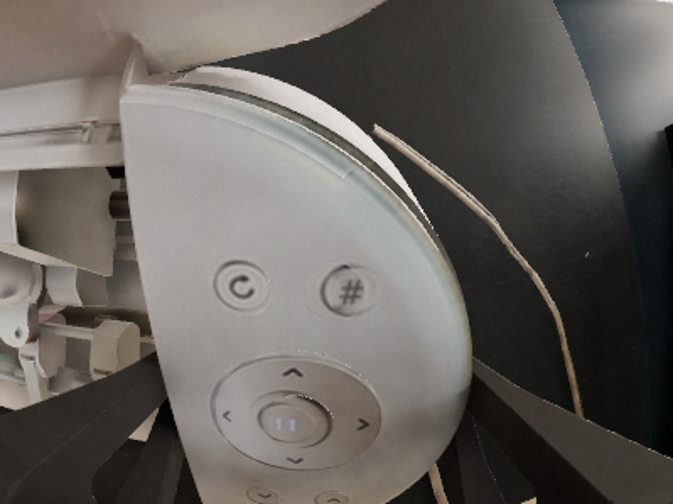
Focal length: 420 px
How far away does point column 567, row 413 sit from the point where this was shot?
7cm
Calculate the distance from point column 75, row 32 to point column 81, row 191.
6cm
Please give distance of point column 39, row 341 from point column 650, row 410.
30cm
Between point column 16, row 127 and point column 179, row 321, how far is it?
6cm
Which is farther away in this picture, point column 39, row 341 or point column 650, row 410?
Point column 650, row 410
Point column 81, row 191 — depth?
11cm
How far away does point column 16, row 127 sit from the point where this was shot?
7cm
